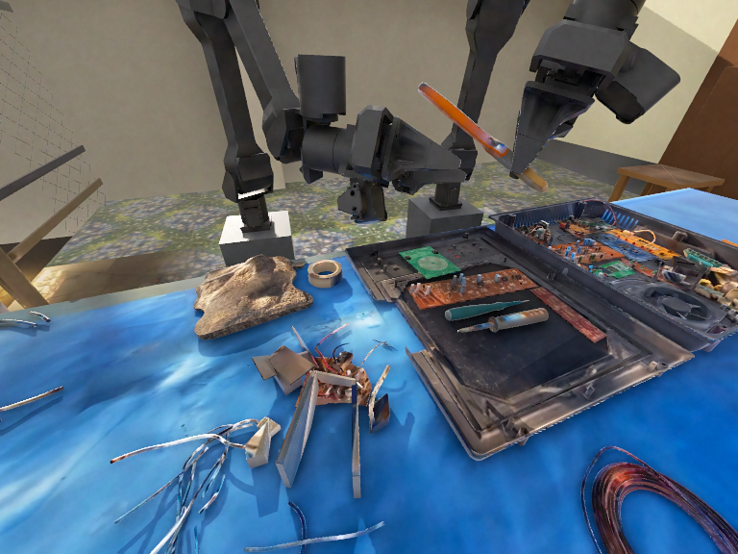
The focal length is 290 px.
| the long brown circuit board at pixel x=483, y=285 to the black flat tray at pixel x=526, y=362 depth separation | 12 cm. |
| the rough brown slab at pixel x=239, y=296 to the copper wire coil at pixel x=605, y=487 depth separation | 18 cm. |
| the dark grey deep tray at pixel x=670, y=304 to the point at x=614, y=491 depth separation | 17 cm. |
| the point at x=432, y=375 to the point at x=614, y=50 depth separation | 11 cm. |
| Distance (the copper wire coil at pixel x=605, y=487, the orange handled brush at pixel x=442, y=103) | 39 cm. |
